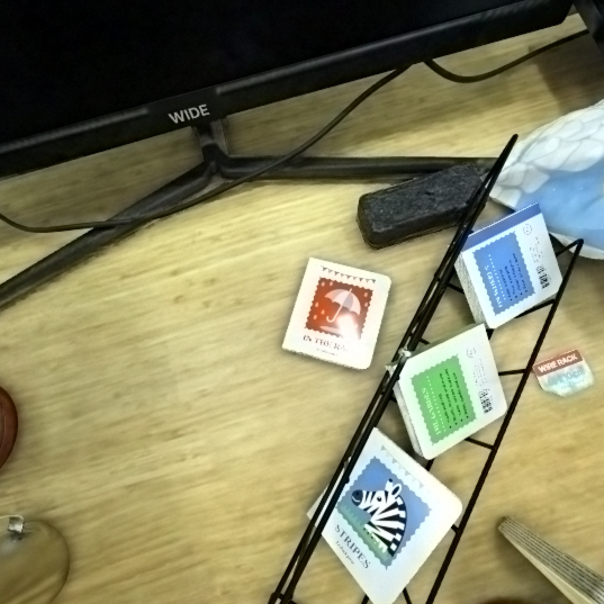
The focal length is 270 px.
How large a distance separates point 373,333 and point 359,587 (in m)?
0.23

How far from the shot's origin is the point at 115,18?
0.25 meters

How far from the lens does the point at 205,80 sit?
0.28m

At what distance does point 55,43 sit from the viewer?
0.817 ft

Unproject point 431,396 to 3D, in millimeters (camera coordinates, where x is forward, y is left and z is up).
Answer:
(209, -110, -85)

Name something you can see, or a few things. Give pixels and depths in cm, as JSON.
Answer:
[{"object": "white board book", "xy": [447, 372], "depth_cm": 21.6}, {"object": "gold metal pitcher", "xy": [20, 555], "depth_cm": 20.6}]

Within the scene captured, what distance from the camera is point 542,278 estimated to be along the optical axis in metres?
0.26

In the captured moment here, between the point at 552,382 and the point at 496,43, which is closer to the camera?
the point at 552,382

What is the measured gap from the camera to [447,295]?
283 millimetres

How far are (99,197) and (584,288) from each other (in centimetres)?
55.1

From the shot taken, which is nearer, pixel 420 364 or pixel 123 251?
pixel 420 364

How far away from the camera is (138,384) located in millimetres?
285

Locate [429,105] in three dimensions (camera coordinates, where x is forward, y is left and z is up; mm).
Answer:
(375, -159, 222)

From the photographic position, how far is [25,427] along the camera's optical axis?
281 mm

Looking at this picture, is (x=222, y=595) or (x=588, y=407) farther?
(x=588, y=407)

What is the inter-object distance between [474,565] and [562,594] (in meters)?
0.08

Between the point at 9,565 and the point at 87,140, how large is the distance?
0.36m

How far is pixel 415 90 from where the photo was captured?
385 mm
